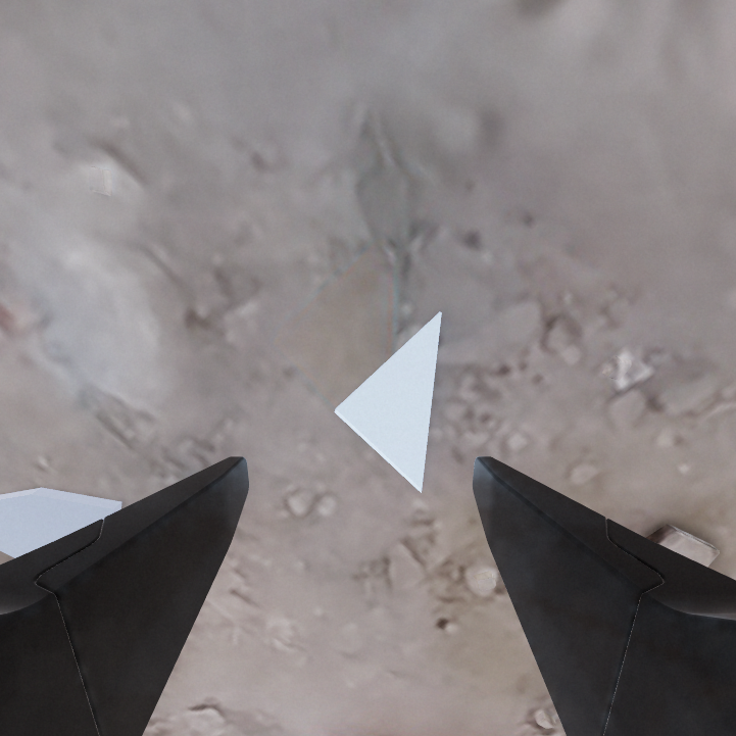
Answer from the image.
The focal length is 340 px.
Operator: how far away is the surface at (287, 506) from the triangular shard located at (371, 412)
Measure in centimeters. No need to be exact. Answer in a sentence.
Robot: The direct distance between the triangular shard located at (371, 412) and the surface at (287, 506) works out to 6 centimeters.
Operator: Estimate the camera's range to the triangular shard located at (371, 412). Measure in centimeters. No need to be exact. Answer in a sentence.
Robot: The triangular shard located at (371, 412) sits 14 centimeters from the camera.
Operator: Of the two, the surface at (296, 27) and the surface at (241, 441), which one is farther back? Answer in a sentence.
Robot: Out of the surface at (296, 27) and the surface at (241, 441), the one further from the camera is the surface at (241, 441).
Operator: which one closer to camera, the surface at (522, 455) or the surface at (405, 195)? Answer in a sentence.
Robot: The nearer to the camera, of the surface at (522, 455) and the surface at (405, 195), is the surface at (405, 195).
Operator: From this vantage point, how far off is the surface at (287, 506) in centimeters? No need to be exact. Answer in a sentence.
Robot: The distance between the lens and the surface at (287, 506) is 15 centimeters.
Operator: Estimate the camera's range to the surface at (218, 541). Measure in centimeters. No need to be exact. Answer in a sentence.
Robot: From the look of it, the surface at (218, 541) is 8 centimeters from the camera.
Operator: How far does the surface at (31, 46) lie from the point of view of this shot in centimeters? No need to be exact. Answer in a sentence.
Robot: Seen from the camera, the surface at (31, 46) lies at a depth of 11 centimeters.
